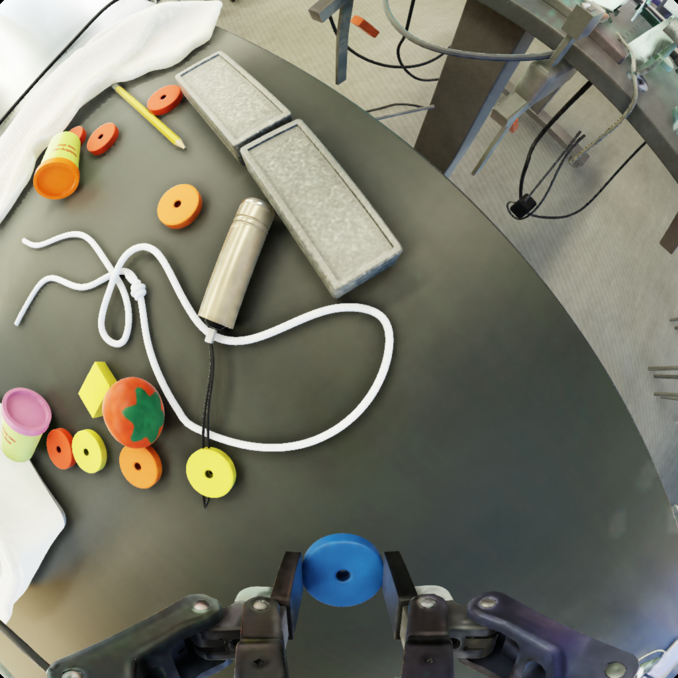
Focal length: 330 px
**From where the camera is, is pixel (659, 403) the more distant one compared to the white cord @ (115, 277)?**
Yes.

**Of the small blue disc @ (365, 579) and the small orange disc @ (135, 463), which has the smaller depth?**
small blue disc

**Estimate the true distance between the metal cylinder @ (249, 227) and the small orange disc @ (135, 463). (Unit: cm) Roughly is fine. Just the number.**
19

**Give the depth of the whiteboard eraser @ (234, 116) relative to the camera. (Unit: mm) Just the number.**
198

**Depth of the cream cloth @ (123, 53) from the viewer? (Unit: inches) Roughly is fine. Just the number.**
8

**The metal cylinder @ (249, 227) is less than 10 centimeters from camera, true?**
No.

